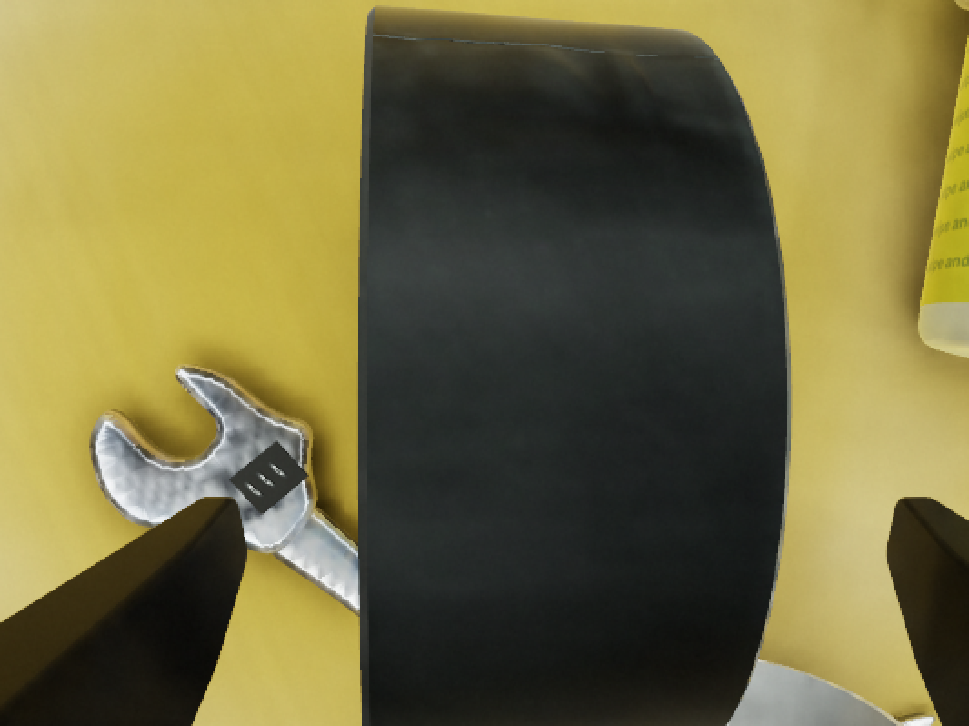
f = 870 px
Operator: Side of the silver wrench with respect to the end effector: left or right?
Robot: left
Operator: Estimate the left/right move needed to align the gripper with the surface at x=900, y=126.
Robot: right 9.2 cm
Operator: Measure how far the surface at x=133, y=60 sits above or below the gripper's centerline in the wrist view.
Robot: up 4.4 cm
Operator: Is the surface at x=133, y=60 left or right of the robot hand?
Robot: left
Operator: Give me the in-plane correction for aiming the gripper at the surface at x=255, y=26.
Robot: left 7.4 cm and up 5.1 cm
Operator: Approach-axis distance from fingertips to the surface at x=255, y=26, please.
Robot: 12.5 cm
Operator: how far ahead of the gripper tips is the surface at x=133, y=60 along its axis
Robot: 11.6 cm
